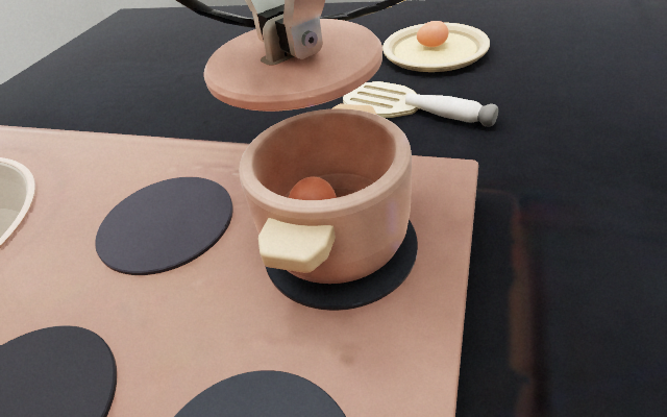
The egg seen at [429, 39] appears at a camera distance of 22 inches.
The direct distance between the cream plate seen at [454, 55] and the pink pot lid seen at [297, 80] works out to 15 inches.
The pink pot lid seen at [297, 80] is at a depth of 9 inches.
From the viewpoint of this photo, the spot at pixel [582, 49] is 21 inches away.
